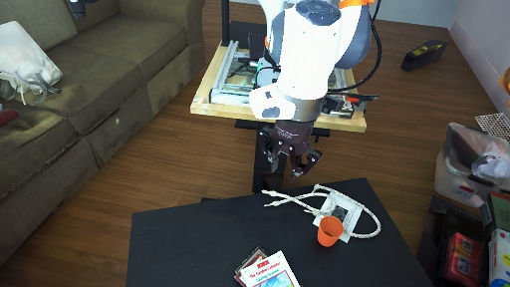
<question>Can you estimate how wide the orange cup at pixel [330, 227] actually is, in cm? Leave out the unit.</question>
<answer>8</answer>
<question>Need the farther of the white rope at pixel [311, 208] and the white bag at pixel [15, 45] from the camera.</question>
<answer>white bag</answer>
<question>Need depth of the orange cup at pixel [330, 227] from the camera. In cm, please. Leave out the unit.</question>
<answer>96</answer>
